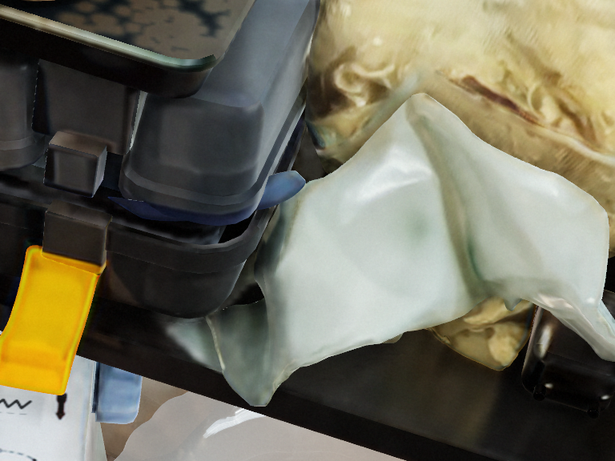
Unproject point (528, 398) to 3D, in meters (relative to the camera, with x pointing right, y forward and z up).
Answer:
(0.081, 0.556, -0.062)

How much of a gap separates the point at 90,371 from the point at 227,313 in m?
0.119

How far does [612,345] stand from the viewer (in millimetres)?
498

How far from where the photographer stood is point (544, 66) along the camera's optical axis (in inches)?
20.34

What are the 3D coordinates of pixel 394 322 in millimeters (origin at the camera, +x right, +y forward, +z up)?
(30, 522, -32)

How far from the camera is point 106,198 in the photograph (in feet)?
1.747

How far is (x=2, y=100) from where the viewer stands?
0.499 meters

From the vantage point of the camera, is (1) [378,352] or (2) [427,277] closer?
(2) [427,277]

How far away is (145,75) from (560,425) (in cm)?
20.0

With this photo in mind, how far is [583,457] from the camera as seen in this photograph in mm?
539

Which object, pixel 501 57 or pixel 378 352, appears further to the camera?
pixel 378 352

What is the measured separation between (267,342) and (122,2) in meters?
0.133

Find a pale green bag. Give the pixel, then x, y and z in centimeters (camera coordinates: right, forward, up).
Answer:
(359,275), at (1.8, 52.0, -1.6)

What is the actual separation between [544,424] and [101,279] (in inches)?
6.62

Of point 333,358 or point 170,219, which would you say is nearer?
point 170,219

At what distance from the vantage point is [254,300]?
57.2 centimetres

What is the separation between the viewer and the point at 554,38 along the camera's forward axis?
0.517m

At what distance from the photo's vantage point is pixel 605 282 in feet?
2.013
